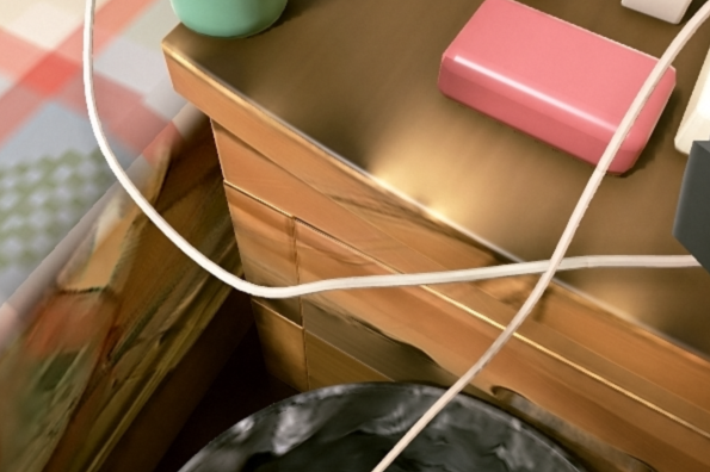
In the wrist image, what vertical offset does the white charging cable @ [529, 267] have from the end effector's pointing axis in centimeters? Down by 8.2 cm.
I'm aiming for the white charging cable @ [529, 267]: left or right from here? Right.
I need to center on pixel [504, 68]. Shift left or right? Right.
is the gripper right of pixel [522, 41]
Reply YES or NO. NO.
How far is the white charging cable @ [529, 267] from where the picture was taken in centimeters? 22.2 cm.
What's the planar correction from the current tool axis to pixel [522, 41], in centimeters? Right by 6.8 cm / down by 2.1 cm.
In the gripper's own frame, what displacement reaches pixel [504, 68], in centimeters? Right by 6.0 cm / down by 2.9 cm / forward by 16.7 cm.
